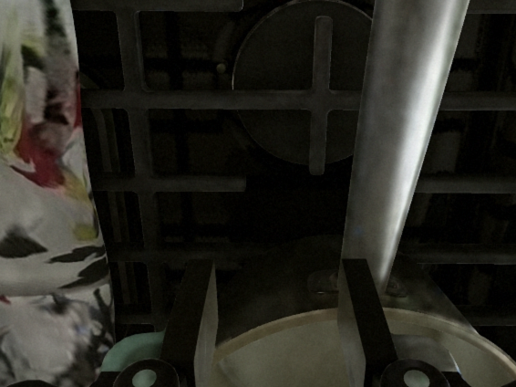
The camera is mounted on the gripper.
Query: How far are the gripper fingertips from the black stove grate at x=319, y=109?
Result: 15.4 cm
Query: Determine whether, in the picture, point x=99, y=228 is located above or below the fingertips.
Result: above
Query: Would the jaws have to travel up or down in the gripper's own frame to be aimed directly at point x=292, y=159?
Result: down
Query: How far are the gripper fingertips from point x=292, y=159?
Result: 18.9 cm
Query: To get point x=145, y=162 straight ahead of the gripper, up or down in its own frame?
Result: down
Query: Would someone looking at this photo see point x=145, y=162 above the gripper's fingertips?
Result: yes
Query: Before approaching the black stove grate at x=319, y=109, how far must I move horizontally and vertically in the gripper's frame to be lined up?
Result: right by 2.6 cm; up by 1.1 cm
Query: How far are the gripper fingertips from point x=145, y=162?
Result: 17.0 cm
